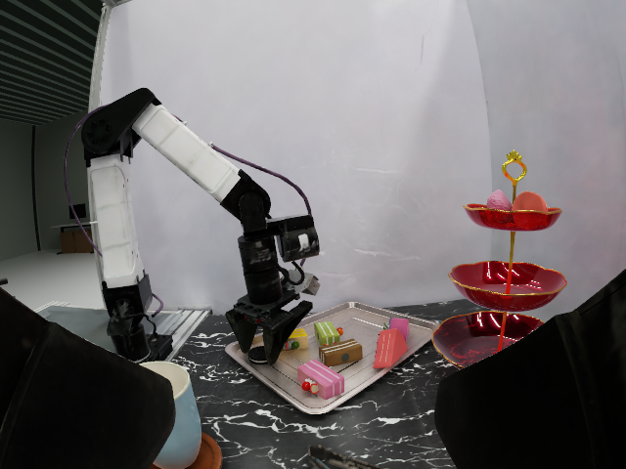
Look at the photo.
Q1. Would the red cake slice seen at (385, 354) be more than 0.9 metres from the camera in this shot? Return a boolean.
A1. false

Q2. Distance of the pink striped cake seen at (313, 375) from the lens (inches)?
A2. 15.6 inches, roughly.

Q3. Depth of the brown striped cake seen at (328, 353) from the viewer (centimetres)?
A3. Approximately 46.3 centimetres.

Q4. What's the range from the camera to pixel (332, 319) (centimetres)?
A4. 65.7 centimetres or so.

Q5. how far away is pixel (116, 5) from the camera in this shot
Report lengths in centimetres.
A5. 63.1 centimetres, roughly.

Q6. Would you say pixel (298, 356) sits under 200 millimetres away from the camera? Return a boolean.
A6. false

